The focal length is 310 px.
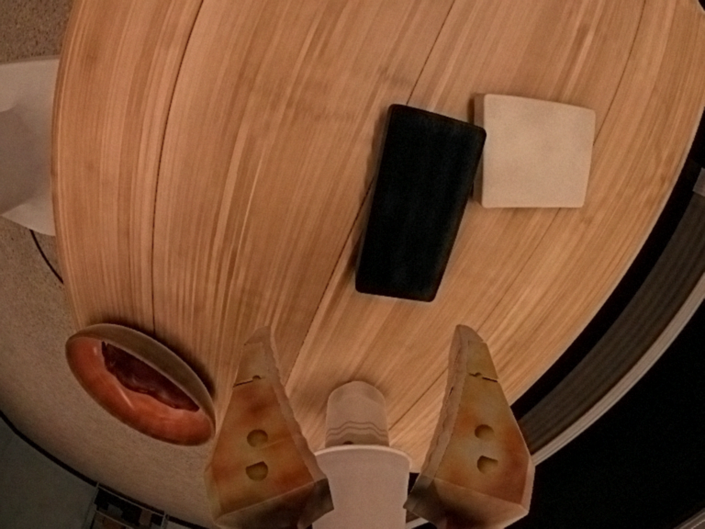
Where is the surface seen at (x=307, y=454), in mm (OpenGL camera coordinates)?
(-13, -55, -78)

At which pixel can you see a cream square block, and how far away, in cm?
(542,136), 16.6 cm

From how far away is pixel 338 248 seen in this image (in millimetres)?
232

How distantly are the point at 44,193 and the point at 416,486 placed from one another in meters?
0.66

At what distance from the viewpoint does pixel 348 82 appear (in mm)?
171

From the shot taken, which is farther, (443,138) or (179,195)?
(179,195)

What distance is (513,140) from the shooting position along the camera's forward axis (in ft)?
0.55

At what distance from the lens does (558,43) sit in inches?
5.73

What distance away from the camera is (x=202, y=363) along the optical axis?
0.30 metres

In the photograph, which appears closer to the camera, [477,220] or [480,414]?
[480,414]

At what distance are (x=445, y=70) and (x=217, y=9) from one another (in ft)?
0.52

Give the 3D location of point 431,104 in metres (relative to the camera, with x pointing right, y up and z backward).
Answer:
(0.052, 0.104, -0.178)

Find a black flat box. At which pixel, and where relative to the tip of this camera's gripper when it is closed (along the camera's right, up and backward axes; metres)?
(412, 241), offset (0.033, 0.051, -0.044)

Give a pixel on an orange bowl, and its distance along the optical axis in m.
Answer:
(128, 404), 0.319 m

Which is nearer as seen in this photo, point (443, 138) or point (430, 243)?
point (443, 138)

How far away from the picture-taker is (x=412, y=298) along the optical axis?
222 millimetres

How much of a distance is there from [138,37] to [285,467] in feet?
0.89

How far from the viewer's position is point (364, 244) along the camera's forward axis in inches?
7.92

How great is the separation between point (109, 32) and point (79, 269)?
239 mm

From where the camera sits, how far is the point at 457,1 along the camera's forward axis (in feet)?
0.46
